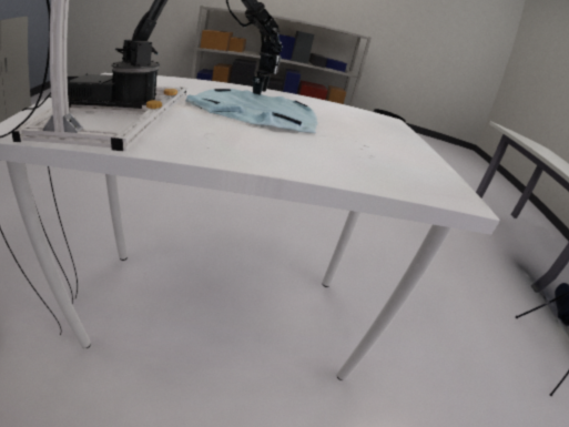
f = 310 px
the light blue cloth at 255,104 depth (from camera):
0.689 metres.
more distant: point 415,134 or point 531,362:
Point 531,362.
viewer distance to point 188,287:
1.117 metres.
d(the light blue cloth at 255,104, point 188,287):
0.753 metres.
